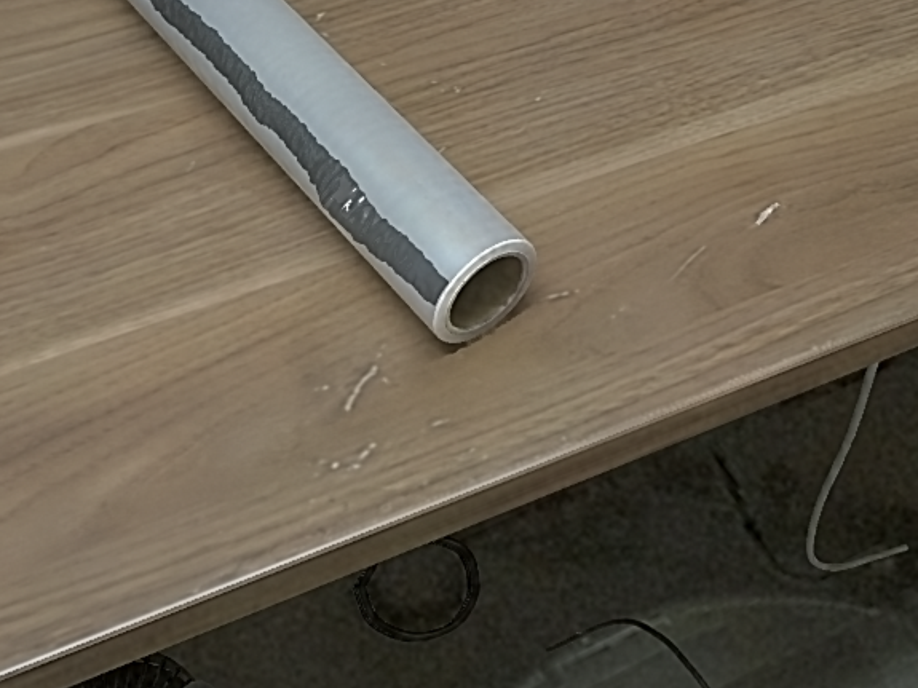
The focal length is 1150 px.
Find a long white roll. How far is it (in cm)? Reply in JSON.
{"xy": [404, 217], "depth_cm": 38.9}
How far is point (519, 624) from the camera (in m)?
1.30
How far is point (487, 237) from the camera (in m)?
0.38
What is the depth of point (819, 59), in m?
0.50
